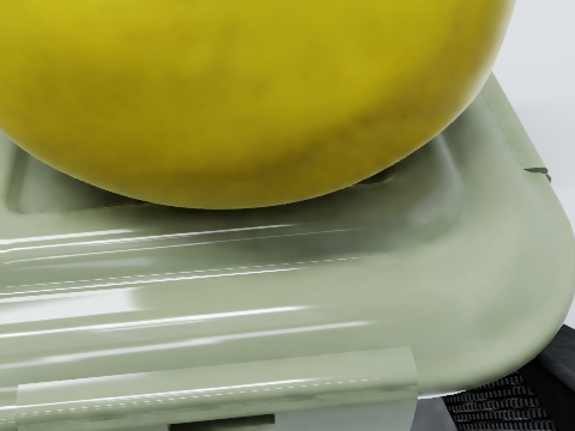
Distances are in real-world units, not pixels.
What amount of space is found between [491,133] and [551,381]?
36 millimetres

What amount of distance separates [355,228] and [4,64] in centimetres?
4.4

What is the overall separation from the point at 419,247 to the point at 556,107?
165mm

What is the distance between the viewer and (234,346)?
6.8 cm

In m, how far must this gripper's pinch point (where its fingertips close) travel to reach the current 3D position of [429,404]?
0.06

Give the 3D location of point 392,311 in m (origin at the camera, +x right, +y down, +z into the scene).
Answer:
(0.012, 0.011, 0.070)

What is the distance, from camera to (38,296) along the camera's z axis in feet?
0.23

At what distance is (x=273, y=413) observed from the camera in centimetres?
7.0

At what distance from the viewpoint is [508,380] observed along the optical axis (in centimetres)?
9.2

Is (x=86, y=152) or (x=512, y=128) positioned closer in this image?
(x=86, y=152)

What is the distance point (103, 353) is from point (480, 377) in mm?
44

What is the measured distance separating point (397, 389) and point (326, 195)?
25mm

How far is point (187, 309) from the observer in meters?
0.07

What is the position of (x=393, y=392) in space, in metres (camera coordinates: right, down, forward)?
(0.012, 0.020, 0.068)

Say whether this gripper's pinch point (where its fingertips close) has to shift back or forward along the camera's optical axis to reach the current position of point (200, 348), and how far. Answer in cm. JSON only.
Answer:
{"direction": "back", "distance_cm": 5.5}

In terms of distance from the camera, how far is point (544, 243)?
0.258ft

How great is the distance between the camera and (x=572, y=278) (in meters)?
0.08

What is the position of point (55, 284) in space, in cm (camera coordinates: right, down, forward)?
(-2.9, 0.9, 7.0)

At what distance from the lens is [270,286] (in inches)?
2.79

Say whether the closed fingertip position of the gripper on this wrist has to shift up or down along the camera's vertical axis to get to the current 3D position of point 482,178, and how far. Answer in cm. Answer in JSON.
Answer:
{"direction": "up", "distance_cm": 2.7}

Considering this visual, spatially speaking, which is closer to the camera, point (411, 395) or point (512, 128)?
point (411, 395)

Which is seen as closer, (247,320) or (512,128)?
(247,320)

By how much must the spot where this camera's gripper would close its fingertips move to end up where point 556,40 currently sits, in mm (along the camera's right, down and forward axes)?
(121, -92, 116)

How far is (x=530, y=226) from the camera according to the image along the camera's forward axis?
79 mm
